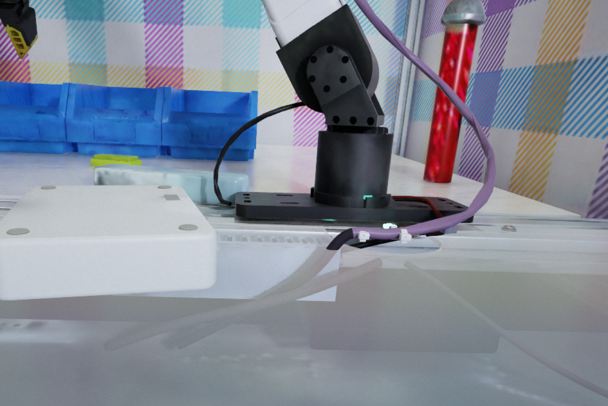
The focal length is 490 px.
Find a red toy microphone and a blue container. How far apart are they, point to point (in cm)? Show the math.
Red toy microphone: pixel (459, 42), depth ≈ 60.7 cm
Blue container: pixel (128, 114), depth ≈ 77.4 cm
Offset in the image plane ≈ 45.5 cm
Depth offset = 77.4 − 60.7 = 16.7 cm
Total distance = √(offset in the image plane² + depth offset²) = √(45.5² + 16.7²) = 48.5 cm
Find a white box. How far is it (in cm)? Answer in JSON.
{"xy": [56, 229], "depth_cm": 24.0}
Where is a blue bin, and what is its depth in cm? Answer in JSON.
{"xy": [43, 119], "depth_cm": 77.0}
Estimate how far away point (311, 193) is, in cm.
43.7
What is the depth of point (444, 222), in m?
0.337
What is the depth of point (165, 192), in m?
0.345
